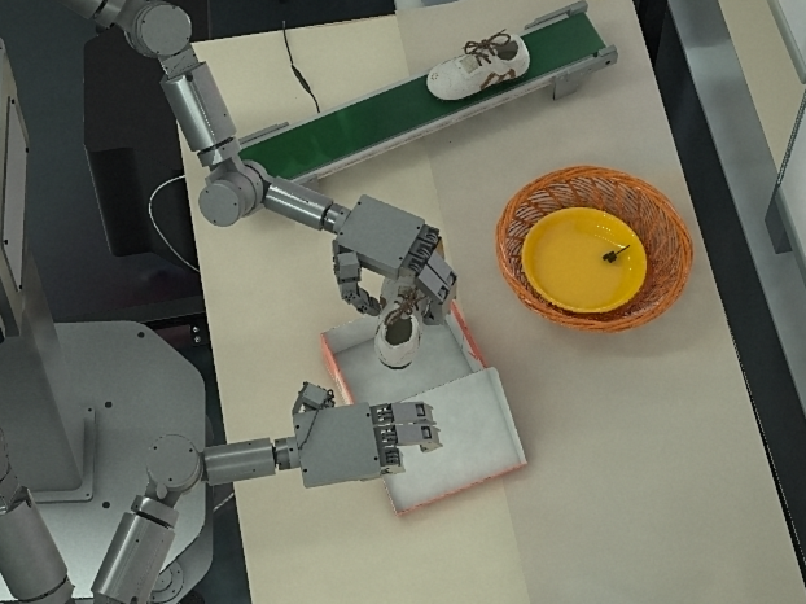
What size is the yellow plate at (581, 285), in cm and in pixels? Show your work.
Real span ≈ 19.7 cm
Edges: (522, 260), (646, 260)
Apparent span = 646 − 522 = 124 px
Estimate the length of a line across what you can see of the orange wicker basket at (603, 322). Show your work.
Real span ≈ 31.1 cm
Edges: (496, 224), (689, 272)
Apparent span = √((689 − 496)² + (272 − 224)²) = 199 px
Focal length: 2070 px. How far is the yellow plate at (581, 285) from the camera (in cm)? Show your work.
Distance = focal length × real span / apparent span = 2070 × 19.7 / 124 = 328.9 cm
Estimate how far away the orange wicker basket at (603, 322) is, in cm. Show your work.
Distance = focal length × real span / apparent span = 2070 × 31.1 / 199 = 323.5 cm
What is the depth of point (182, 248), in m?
4.060
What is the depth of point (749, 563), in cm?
307.9
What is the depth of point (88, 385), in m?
3.584
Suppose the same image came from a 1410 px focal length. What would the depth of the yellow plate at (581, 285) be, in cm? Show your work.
Distance = focal length × real span / apparent span = 1410 × 19.7 / 124 = 224.0 cm
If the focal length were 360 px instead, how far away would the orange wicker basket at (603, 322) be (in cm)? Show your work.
Distance = focal length × real span / apparent span = 360 × 31.1 / 199 = 56.3 cm
